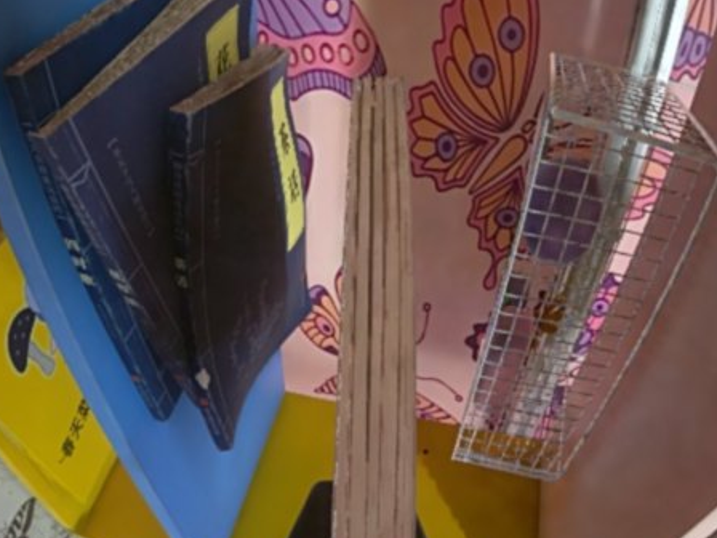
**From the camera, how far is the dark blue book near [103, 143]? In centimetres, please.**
15.3 centimetres

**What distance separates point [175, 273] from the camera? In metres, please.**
0.215 metres

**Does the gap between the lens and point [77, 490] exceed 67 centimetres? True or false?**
false

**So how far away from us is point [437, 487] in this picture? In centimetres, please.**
44.1 centimetres

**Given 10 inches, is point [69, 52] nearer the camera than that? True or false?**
true

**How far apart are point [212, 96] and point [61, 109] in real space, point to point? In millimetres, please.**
63 millimetres

